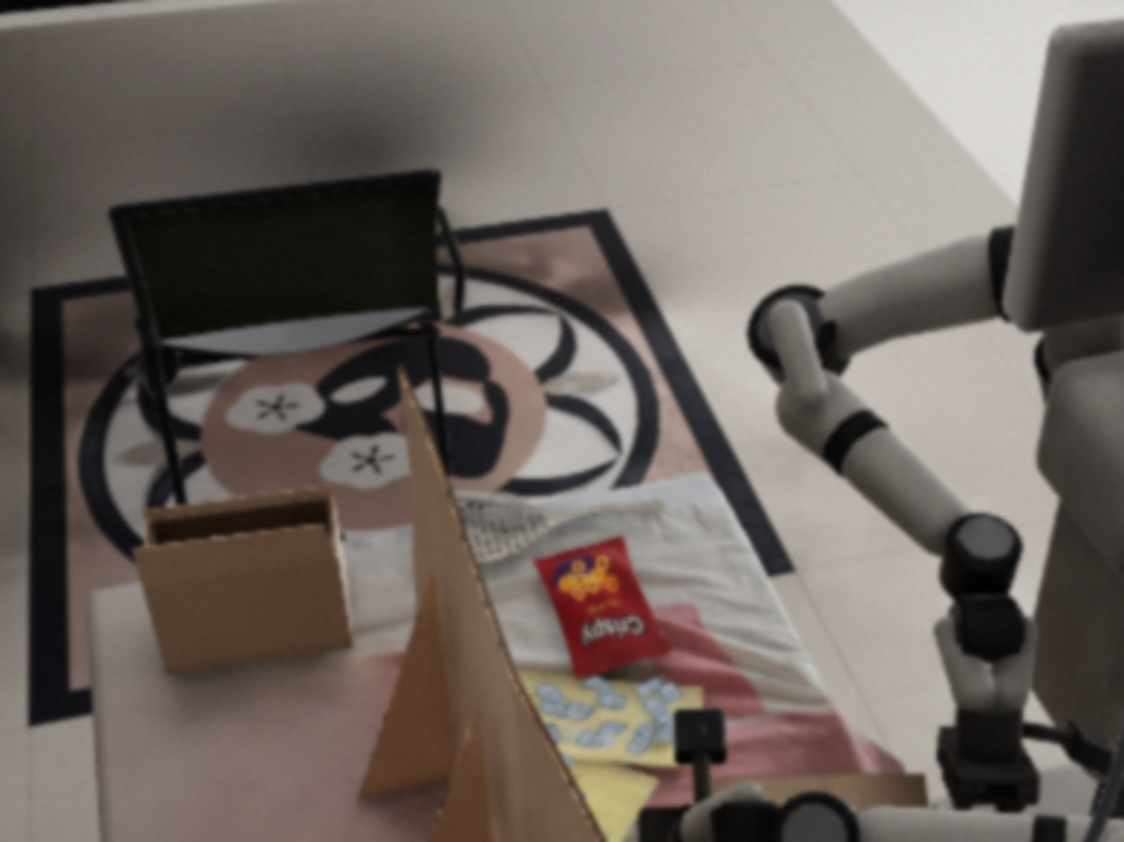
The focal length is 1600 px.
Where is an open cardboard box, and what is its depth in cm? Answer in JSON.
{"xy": [272, 578], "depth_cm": 172.5}
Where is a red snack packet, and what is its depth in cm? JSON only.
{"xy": [598, 598], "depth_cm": 184.2}
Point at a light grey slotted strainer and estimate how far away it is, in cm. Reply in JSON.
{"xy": [488, 534], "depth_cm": 196.7}
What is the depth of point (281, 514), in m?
1.808
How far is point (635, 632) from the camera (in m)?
1.812
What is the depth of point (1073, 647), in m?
1.550
